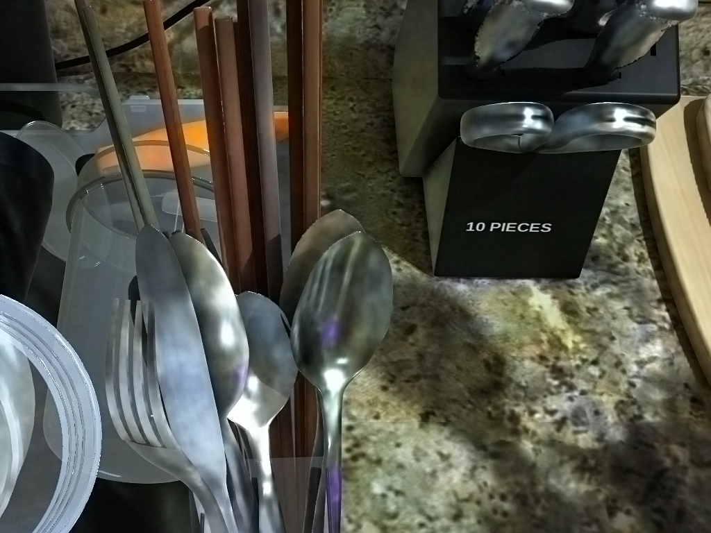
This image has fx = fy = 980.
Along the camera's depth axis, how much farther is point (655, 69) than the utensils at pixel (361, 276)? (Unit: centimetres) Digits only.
17.3
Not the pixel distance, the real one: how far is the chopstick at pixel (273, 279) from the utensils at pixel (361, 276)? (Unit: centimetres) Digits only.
4.3
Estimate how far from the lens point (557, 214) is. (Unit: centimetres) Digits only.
59.2
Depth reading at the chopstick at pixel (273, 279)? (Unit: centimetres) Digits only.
37.2
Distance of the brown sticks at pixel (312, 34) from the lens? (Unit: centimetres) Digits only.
33.2
